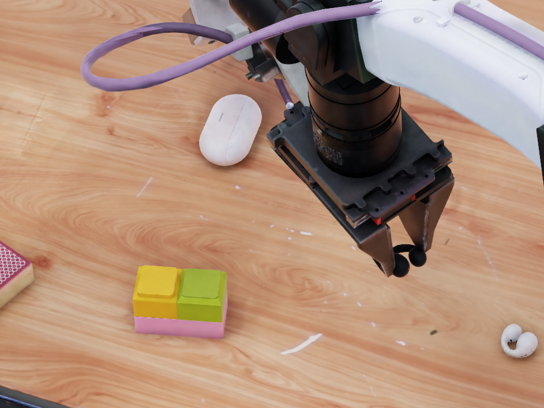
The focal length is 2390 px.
[INFO] point x=115, y=61 to the white wireless earbud located at x=526, y=344 straight line (metres): 0.43
[INFO] point x=472, y=188 to the black wireless earbud located at x=415, y=255 straight line (metres): 0.23
[INFO] point x=165, y=114 to the white charging case located at x=217, y=135 straight line (metres): 0.07
[INFO] point x=216, y=180 to point x=469, y=94 straight line (metres): 0.55
[INFO] point x=205, y=82 to point x=57, y=18 straight line (metres): 0.14
[INFO] the black wireless earbud located at x=415, y=255 depth estimate (metres): 1.60
